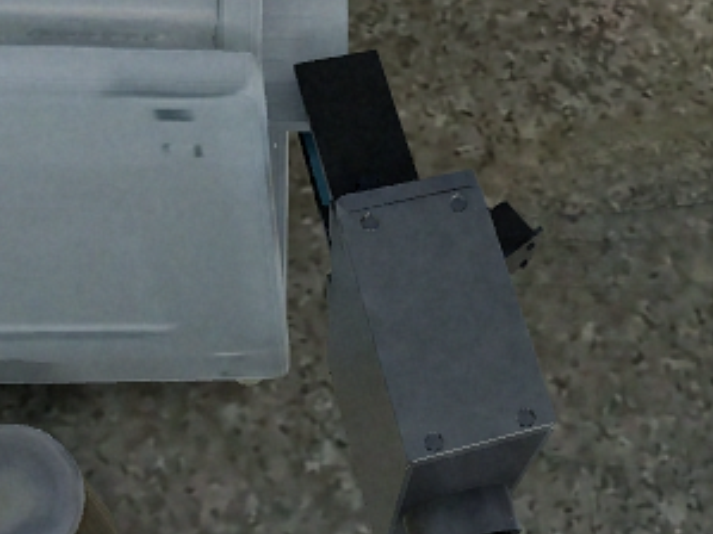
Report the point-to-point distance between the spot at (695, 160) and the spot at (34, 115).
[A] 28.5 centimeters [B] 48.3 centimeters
[B]

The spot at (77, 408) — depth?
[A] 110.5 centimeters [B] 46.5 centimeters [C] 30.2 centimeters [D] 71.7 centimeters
[D]

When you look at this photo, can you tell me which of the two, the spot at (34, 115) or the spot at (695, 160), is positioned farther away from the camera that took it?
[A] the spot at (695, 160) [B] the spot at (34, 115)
[A]

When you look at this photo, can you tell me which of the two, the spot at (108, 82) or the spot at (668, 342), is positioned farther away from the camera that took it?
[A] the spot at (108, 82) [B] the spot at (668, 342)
[B]

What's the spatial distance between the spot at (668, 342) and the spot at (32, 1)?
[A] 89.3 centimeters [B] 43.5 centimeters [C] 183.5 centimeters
[B]

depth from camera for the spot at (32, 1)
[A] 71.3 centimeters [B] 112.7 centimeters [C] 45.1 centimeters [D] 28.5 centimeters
[C]

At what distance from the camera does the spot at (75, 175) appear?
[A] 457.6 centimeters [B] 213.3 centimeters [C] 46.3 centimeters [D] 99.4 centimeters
[C]

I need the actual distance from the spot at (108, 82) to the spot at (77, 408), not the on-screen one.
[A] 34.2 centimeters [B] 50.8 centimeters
[A]

